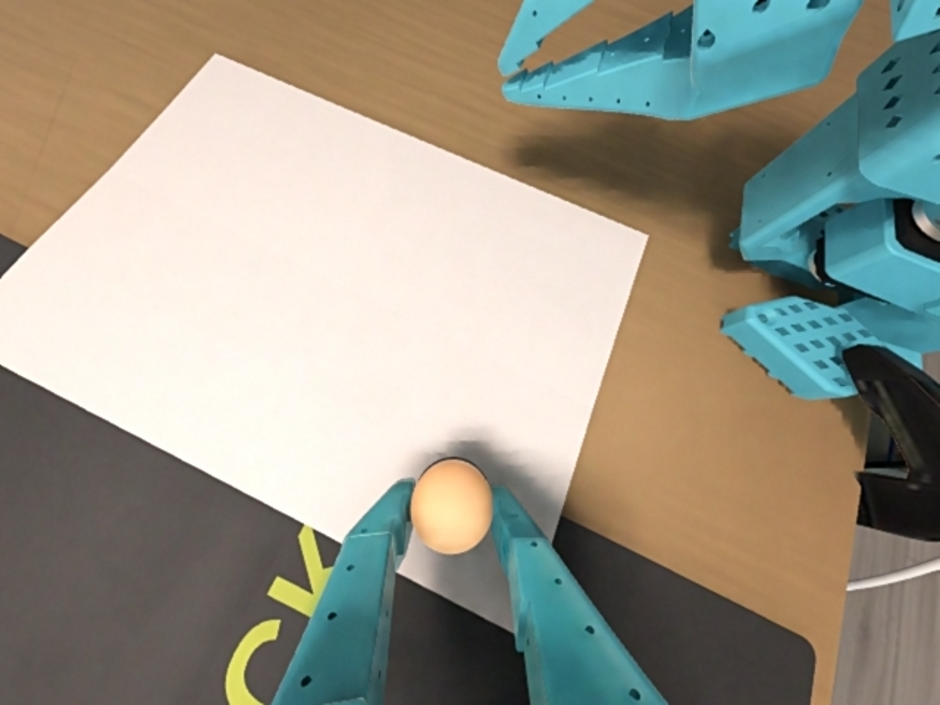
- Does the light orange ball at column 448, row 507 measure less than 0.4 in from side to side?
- no
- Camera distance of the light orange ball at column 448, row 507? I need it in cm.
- approx. 8.2 cm
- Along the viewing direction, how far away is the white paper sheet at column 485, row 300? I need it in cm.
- approx. 16.3 cm
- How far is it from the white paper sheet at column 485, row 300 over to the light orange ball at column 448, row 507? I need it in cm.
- approx. 10.8 cm
